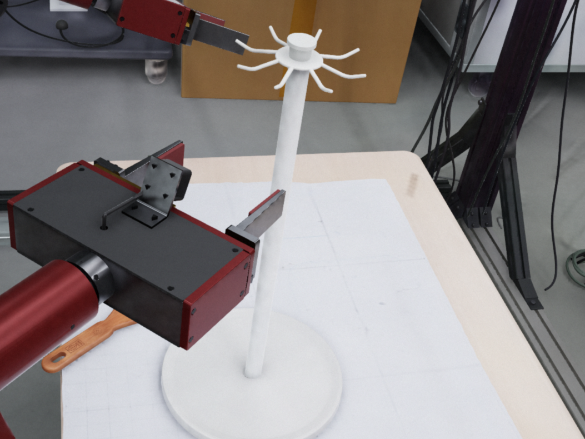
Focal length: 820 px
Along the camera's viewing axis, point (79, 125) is 247.3 centimetres out.
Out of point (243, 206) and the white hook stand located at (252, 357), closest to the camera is the white hook stand located at (252, 357).
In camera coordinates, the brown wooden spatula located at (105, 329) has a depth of 96.8 centimetres.
